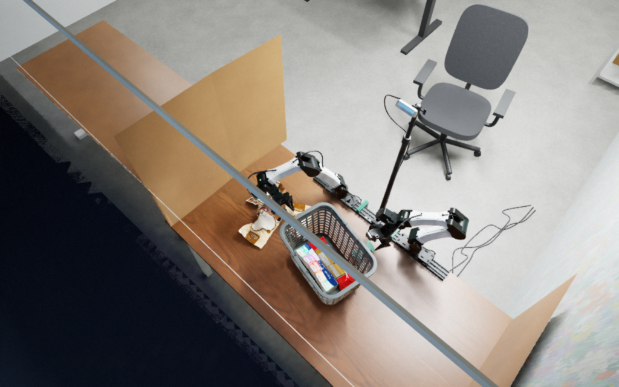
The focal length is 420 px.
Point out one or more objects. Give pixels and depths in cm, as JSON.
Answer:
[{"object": "grey plastic basket", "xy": [306, 214], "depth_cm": 202.9}]

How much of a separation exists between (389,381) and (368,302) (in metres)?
0.366

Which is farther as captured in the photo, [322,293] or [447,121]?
[447,121]

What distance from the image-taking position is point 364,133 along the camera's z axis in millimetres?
3608

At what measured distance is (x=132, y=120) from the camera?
271.0 cm

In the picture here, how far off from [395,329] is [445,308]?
28.0 centimetres

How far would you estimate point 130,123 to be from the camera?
2.699 m

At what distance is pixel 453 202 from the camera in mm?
3240

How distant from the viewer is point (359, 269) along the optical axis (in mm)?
2063

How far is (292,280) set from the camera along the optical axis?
213.2 centimetres

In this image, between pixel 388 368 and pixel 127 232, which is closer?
pixel 388 368

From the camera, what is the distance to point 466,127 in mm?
3016

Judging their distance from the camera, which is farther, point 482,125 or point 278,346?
point 482,125

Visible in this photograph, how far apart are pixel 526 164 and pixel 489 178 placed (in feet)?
1.165

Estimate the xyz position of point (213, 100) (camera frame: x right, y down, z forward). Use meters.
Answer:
(-0.442, -0.429, 1.934)

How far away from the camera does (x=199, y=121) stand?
1951mm

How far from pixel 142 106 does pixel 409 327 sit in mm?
2132

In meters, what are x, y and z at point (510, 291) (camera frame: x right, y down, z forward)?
(1.367, 0.668, 2.865)
